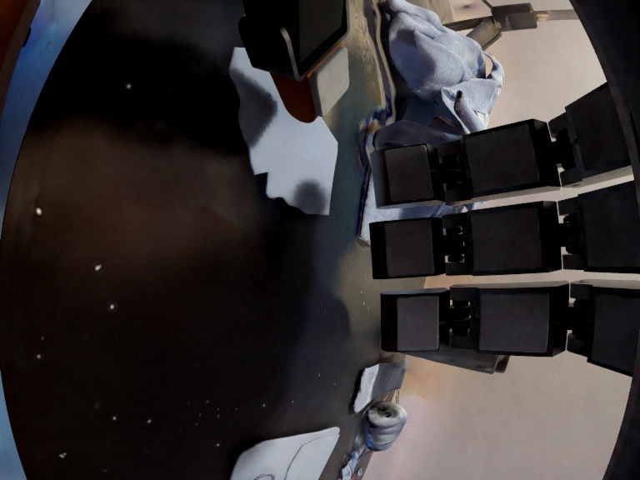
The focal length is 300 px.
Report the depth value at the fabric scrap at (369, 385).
27 centimetres.
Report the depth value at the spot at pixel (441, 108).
22 centimetres.
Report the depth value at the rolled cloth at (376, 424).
27 centimetres.
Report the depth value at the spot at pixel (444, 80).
20 centimetres.
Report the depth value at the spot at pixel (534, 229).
11 centimetres.
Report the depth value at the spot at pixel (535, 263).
11 centimetres.
